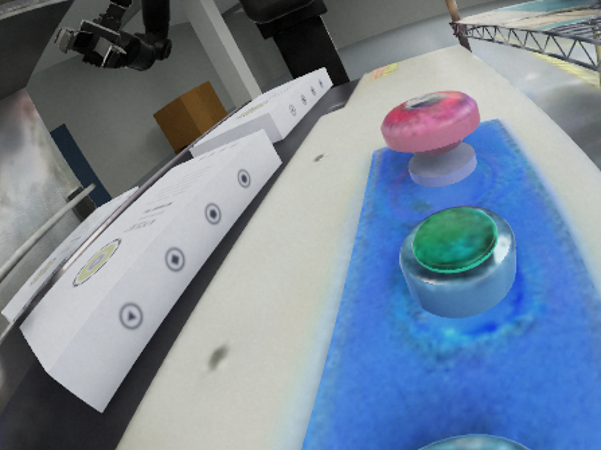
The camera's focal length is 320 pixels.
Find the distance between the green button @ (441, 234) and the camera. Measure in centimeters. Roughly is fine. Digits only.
7
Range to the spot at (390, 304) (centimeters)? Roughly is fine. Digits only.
8
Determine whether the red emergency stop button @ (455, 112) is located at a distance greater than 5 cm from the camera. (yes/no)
yes
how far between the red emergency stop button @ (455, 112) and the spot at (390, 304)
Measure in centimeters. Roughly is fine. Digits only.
7
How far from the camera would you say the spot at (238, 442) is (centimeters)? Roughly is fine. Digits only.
7
